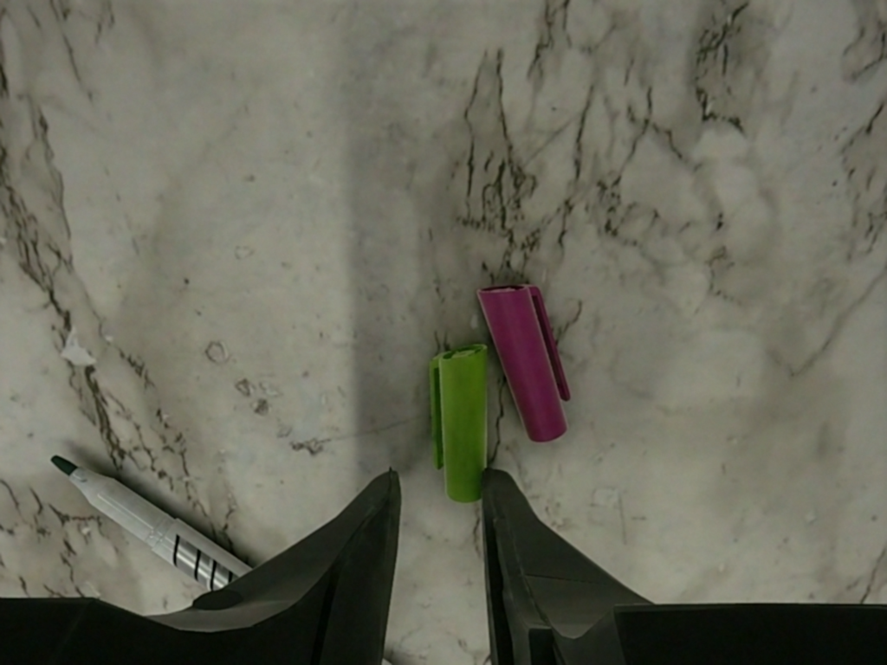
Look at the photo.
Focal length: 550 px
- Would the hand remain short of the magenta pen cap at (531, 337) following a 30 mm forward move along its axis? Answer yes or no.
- no
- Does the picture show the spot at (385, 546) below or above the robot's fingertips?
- In the picture, the spot at (385, 546) is below the robot's fingertips.
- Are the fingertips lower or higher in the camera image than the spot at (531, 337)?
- In the camera image, the fingertips appear lower than the spot at (531, 337).
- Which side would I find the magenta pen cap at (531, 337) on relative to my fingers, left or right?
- Right, I think.
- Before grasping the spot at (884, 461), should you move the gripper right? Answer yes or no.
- yes
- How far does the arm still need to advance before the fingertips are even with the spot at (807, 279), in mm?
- Estimated 32 mm.
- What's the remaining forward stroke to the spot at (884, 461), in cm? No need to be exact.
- Still 1 cm.
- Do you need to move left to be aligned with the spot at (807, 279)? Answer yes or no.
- no
